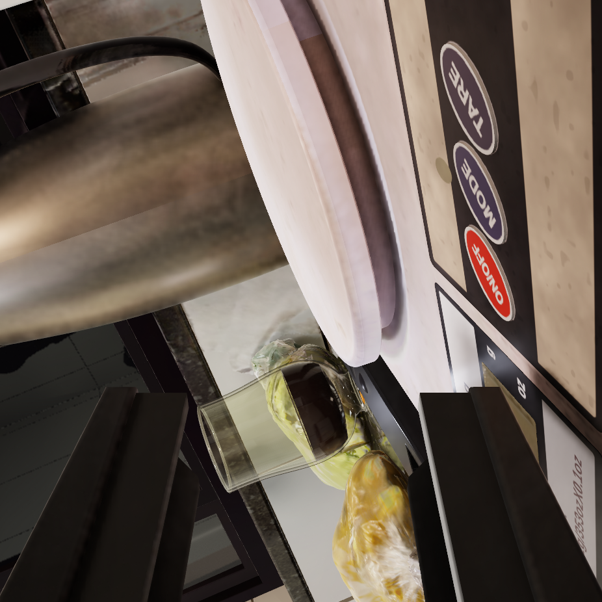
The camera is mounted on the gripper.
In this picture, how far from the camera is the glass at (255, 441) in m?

0.416 metres

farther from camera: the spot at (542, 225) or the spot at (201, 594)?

the spot at (201, 594)

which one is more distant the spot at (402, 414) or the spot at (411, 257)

the spot at (402, 414)

